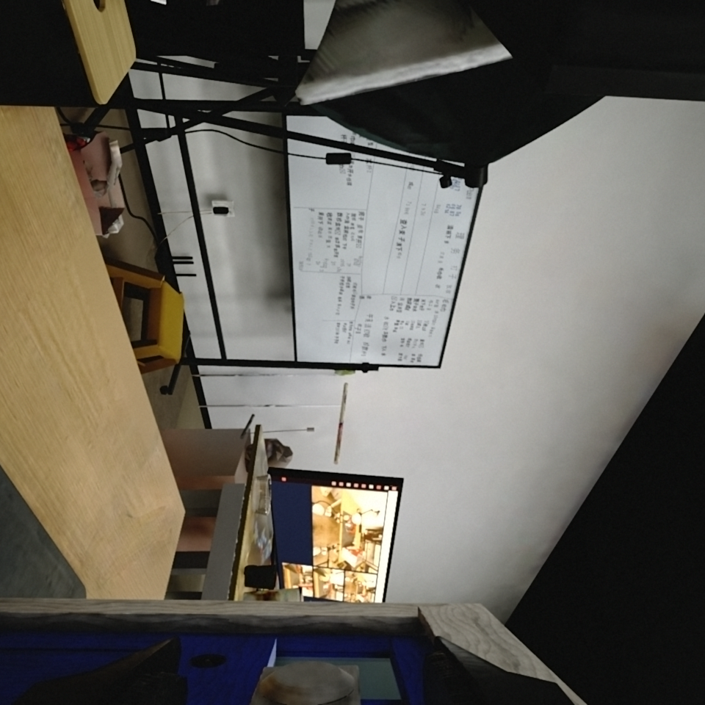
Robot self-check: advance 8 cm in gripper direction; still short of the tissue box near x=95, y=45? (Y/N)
Y
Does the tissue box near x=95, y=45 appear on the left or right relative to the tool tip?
left
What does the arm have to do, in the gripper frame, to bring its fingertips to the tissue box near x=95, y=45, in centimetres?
left 15.2 / up 28.9 / forward 20.7
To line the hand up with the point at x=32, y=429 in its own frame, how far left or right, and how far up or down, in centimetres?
left 23.9 / up 3.6
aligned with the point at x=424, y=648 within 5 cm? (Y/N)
N
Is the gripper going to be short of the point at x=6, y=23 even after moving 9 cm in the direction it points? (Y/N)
Y
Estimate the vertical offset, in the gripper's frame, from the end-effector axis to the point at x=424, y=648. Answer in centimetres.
down 5.5
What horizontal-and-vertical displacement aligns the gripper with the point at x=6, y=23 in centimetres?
left 19.2 / up 28.3
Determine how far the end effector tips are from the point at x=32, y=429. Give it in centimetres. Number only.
40.0
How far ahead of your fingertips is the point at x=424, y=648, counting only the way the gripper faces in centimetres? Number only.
13.5
